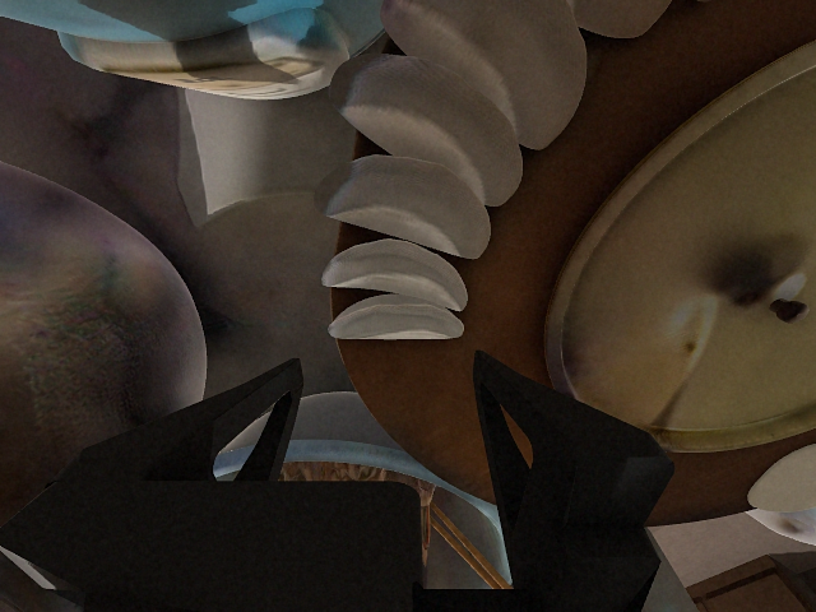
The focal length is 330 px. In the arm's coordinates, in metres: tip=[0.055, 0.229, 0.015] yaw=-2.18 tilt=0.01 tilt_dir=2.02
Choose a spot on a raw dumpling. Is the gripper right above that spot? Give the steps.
Raw dumpling: pixel (358, 320)
Spot straight below the gripper: (390, 338)
Gap right in the image ~ -0.013 m
Gap up in the image ~ 0.014 m
Image right, in the arm's axes = (cos(yaw), sin(yaw)) = (cos(-2.18), sin(-2.18)) = (-0.572, -0.820)
Image up, in the arm's axes = (-sin(yaw), cos(yaw)) = (0.820, -0.572)
Move = gap right * image right + gap up * image up = -0.013 * (-0.572, -0.820) + 0.014 * (0.820, -0.572) = (0.019, 0.003) m
Target = tip + move = (0.055, 0.229) + (0.019, 0.003) = (0.074, 0.232) m
Distance to move = sqrt(0.019**2 + 0.003**2) = 0.019 m
Lined up (within 0.02 m)? 0.019 < 0.02, so yes
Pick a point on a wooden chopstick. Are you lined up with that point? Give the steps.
Wooden chopstick: pixel (490, 571)
Spot straight below the gripper: (390, 338)
Gap right in the image ~ 0.092 m
Gap up in the image ~ -0.298 m
Image right, in the arm's axes = (cos(yaw), sin(yaw)) = (cos(-2.18), sin(-2.18)) = (-0.572, -0.820)
Image up, in the arm's axes = (-sin(yaw), cos(yaw)) = (0.820, -0.572)
Move = gap right * image right + gap up * image up = 0.092 * (-0.572, -0.820) + (-0.298) * (0.820, -0.572) = (-0.297, 0.095) m
Target = tip + move = (0.055, 0.229) + (-0.297, 0.095) = (-0.242, 0.324) m
Distance to move = sqrt((-0.297)**2 + 0.095**2) = 0.312 m
Lined up (within 0.02 m)? 0.312 >= 0.02, so no
